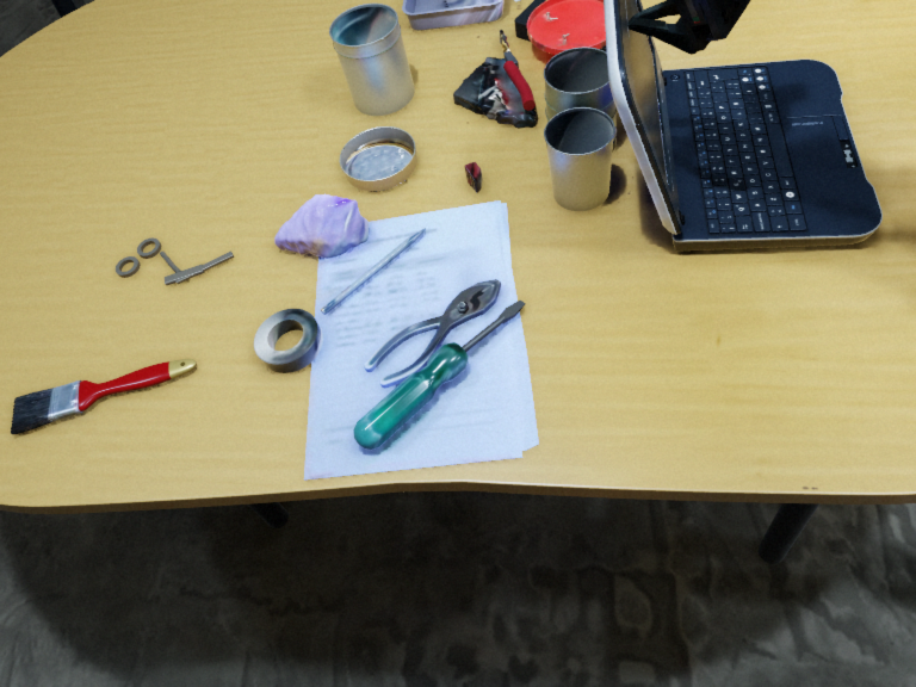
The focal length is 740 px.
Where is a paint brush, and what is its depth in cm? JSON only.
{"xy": [55, 409], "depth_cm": 75.3}
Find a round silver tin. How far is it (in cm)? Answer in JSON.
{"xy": [371, 168], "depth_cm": 89.1}
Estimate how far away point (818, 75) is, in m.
0.83
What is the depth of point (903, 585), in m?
1.24
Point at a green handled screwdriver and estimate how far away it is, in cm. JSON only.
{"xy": [419, 394], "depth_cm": 67.8}
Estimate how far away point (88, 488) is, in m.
0.71
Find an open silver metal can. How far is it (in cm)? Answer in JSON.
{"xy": [354, 42], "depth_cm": 93.8}
